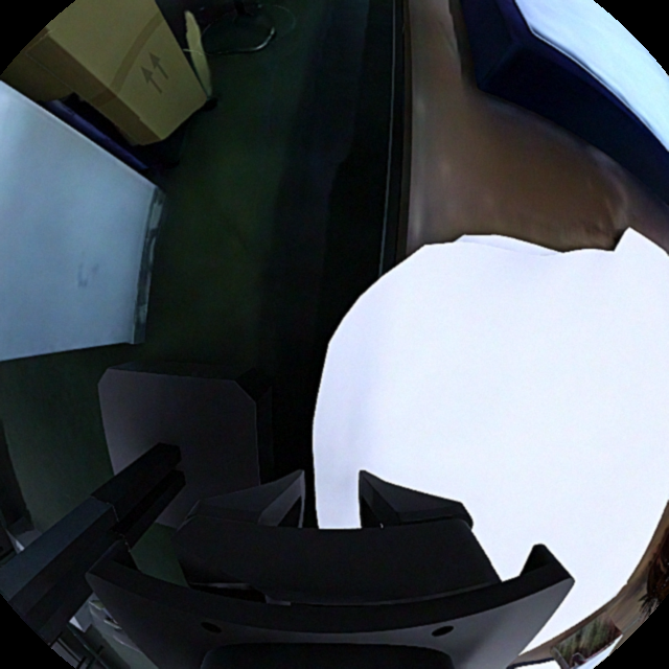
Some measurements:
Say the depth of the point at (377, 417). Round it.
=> Roughly 0.15 m from the viewpoint.
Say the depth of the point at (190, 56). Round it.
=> Roughly 0.91 m from the viewpoint.
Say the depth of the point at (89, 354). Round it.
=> Roughly 1.01 m from the viewpoint.
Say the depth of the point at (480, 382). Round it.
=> Roughly 0.15 m from the viewpoint.
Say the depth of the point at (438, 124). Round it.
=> Roughly 0.14 m from the viewpoint.
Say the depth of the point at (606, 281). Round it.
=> Roughly 0.14 m from the viewpoint.
